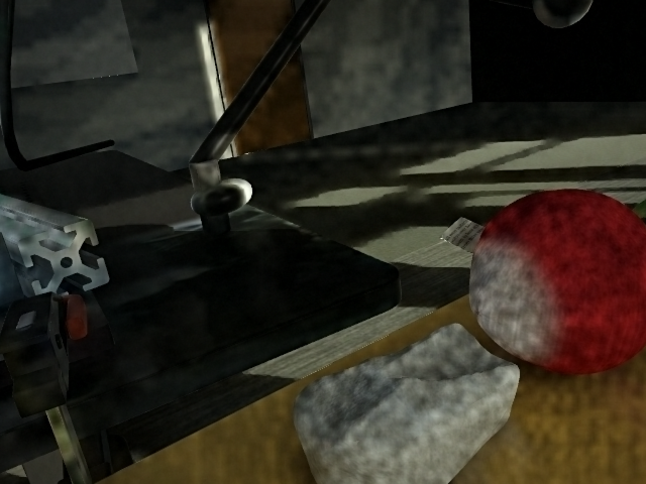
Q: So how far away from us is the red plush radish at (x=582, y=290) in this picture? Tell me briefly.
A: 17.2 cm.
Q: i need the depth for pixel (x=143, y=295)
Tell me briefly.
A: About 31.6 cm.
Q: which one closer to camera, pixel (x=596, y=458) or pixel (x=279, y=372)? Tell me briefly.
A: Looks like pixel (x=596, y=458).
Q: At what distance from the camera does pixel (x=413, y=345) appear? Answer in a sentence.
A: It's roughly 19.8 cm from the lens.
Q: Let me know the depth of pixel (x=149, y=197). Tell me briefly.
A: 59.3 cm, roughly.
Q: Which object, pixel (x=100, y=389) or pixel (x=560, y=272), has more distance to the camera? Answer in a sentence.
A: Pixel (x=100, y=389) is further.
